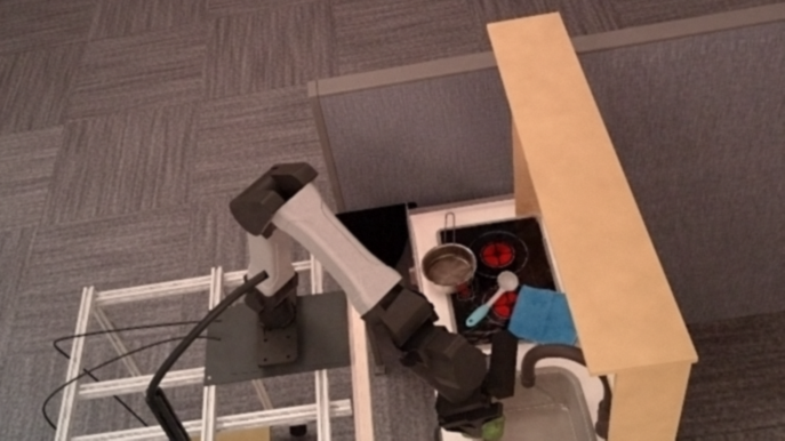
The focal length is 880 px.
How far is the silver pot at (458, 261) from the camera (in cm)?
155.4
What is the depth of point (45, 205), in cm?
286.8
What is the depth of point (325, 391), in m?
1.464
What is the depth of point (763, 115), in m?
1.687
